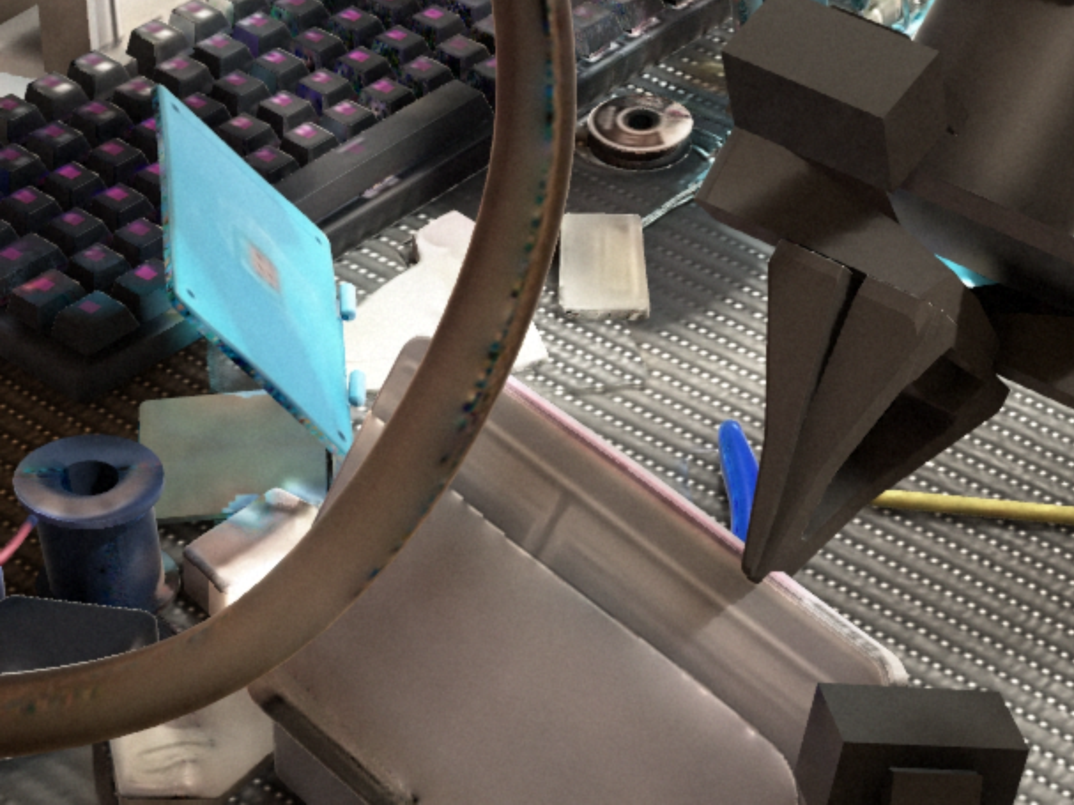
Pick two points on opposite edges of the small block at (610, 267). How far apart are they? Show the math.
Physical span ≈ 2.9 cm
Opposite edges: (559, 267), (645, 267)
Span in pixels = 645 - 559 = 86 px
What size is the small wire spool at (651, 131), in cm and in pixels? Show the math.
Physical span ≈ 3.6 cm
Opposite edges: (589, 131), (691, 131)
Span in pixels = 691 - 589 = 102 px
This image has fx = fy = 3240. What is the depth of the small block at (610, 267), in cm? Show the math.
Distance = focal length · physical span / span in pixels = 3240 · 2.9 / 86 = 109.3 cm
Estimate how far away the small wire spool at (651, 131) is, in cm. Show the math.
Distance = focal length · physical span / span in pixels = 3240 · 3.6 / 102 = 114.4 cm
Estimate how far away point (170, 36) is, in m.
1.145
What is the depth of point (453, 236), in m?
1.097
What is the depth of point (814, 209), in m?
0.763
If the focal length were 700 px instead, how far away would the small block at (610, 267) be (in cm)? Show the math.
Distance = focal length · physical span / span in pixels = 700 · 2.9 / 86 = 23.6 cm
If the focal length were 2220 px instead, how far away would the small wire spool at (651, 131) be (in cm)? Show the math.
Distance = focal length · physical span / span in pixels = 2220 · 3.6 / 102 = 78.4 cm
